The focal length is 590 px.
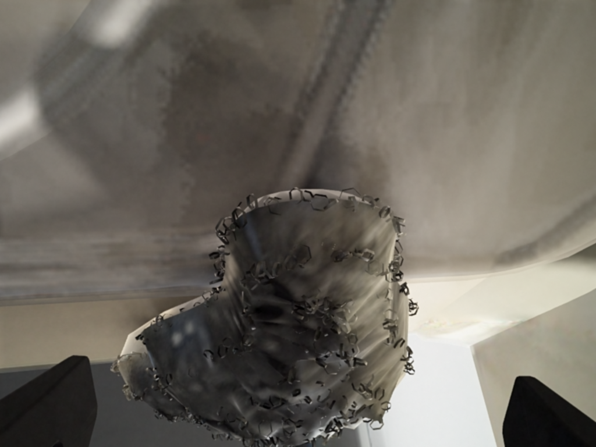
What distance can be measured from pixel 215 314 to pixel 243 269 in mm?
32

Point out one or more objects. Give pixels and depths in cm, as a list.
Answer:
- steel wool scourer [221, 361]: 13.5 cm

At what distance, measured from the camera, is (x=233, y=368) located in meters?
0.134

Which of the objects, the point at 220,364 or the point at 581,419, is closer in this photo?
the point at 581,419

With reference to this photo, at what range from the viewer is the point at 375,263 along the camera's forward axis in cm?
10.5

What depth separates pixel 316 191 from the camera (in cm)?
10.3

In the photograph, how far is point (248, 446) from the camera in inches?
5.54

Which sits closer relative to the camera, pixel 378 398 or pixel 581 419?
pixel 581 419

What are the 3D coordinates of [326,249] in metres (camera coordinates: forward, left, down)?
(0.100, -0.005, 0.004)

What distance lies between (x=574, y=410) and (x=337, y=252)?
44 mm

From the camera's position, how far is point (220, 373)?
0.446ft

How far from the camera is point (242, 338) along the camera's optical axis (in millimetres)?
122

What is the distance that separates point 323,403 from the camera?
0.135 metres

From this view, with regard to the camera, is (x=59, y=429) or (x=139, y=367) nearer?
(x=59, y=429)

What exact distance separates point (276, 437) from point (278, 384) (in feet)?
0.097

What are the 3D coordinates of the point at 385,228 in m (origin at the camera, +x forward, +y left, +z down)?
(0.107, -0.016, 0.001)

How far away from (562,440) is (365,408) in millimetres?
66

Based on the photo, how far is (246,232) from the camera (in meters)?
0.100
